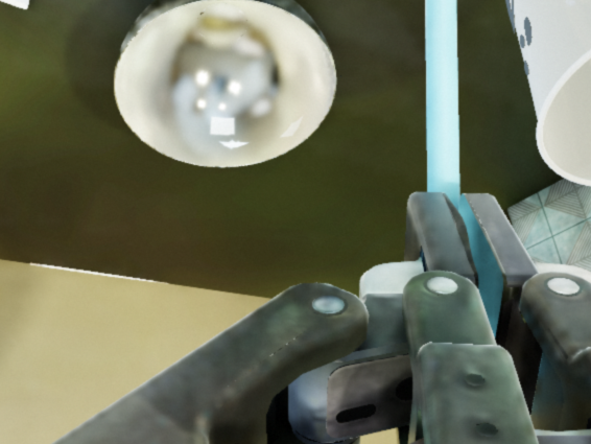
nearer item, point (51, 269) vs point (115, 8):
Point (115, 8).
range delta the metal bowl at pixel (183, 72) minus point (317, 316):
39 cm.
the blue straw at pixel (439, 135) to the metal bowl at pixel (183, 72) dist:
35 cm.
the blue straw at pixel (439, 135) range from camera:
18 cm.
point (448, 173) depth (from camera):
18 cm.
